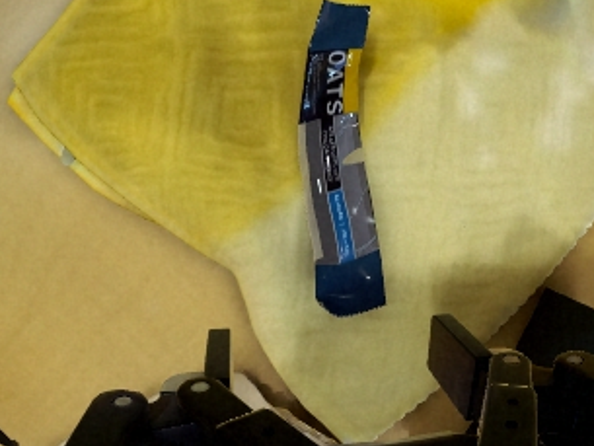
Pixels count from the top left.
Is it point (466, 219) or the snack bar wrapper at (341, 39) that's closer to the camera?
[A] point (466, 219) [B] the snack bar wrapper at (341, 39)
B
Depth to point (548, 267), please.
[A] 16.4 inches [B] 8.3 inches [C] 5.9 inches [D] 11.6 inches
D
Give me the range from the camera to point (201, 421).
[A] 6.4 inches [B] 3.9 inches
B
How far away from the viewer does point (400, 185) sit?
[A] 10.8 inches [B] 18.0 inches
A
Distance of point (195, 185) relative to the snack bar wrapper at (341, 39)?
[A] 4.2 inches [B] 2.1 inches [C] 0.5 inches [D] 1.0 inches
A
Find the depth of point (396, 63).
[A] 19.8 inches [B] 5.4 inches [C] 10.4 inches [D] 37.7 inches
C
